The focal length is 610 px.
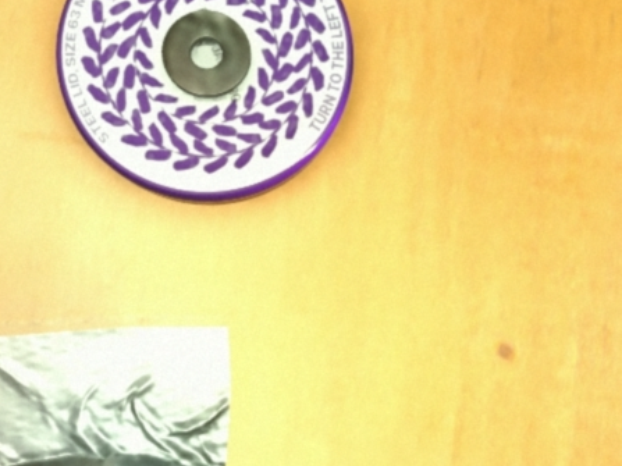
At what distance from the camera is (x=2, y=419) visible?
0.133 metres

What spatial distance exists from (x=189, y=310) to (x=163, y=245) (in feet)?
0.053

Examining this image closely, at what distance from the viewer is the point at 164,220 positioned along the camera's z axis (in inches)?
5.51

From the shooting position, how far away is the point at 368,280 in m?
0.143

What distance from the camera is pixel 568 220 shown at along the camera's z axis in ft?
0.486

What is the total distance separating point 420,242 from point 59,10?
0.329 ft

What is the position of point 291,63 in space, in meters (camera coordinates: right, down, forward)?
(-0.004, -0.038, 0.137)

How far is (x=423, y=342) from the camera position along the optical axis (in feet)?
0.467

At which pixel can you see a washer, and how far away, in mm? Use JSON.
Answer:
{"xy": [177, 56], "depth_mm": 132}

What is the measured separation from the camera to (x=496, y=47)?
15.0 centimetres

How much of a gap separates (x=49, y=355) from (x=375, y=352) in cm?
7.4

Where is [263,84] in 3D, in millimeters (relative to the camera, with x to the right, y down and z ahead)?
(-11, -33, 136)

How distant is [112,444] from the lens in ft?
0.440

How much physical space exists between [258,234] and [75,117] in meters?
0.047

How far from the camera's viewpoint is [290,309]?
14.1cm
